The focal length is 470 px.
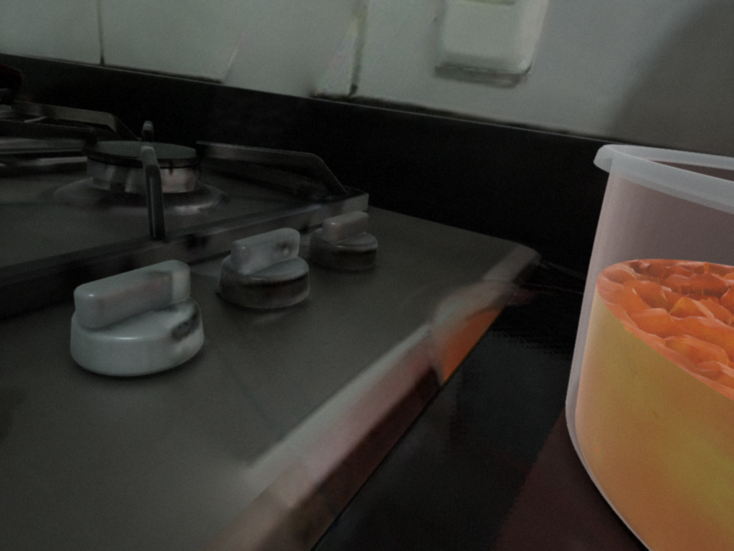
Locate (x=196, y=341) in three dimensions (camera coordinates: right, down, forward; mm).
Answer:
(-54, 21, 149)

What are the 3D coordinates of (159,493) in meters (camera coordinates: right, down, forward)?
(-0.045, 0.047, 0.102)

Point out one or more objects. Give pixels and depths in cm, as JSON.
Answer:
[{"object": "stove knob", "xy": [149, 320], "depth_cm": 14.2}, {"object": "burner cap", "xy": [124, 152], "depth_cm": 29.5}]

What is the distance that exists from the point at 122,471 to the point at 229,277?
91mm

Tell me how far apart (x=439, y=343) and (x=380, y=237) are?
13.1 cm

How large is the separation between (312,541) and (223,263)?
4.72 inches

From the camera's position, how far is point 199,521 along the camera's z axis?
0.318 ft

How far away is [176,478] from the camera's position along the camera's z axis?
0.349 feet

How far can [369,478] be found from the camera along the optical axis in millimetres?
123

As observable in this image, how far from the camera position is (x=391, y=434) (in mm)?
135

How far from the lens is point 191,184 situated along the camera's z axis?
0.324m

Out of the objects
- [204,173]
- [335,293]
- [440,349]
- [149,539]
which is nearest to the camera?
[149,539]

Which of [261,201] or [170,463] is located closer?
[170,463]

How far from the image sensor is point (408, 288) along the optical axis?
229mm

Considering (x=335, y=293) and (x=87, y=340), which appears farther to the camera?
(x=335, y=293)

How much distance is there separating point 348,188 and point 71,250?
20.2 centimetres

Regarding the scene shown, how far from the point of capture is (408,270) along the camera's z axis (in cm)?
25.3

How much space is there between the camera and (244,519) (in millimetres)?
99
